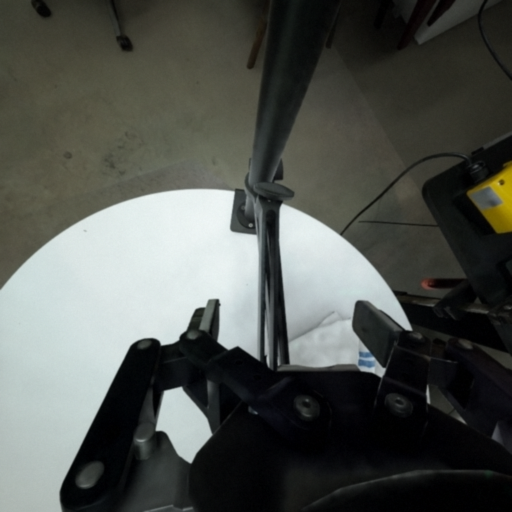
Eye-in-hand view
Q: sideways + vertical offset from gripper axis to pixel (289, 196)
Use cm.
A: right: 1.7; up: 6.9
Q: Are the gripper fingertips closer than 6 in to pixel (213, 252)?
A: no
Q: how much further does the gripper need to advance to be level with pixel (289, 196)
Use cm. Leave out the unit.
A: 8.0
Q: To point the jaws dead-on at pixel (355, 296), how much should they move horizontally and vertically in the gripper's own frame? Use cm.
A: right: 20.0; down: 13.3
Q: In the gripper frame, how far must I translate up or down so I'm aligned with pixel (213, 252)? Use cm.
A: down: 4.4
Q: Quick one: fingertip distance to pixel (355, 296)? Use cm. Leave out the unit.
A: 38.1
